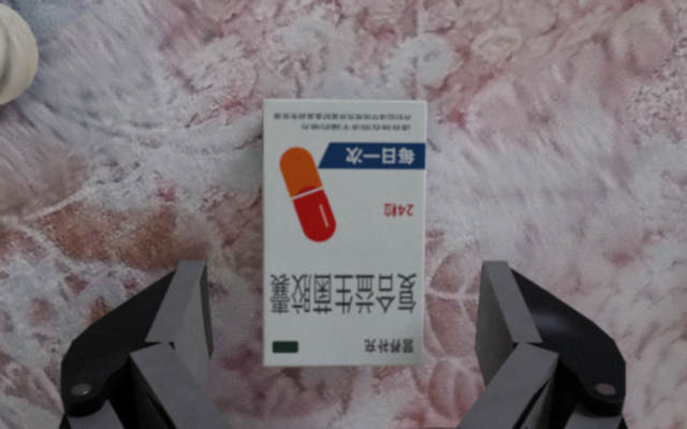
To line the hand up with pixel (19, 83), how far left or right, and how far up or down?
left by 9.0 centimeters, up by 4.9 centimeters

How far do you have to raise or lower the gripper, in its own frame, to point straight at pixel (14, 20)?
up by 6.6 centimeters

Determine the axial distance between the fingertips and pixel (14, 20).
approximately 3.3 centimeters

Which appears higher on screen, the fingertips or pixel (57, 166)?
pixel (57, 166)

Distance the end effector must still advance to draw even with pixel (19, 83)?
approximately 3.1 centimeters

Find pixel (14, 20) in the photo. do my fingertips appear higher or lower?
lower

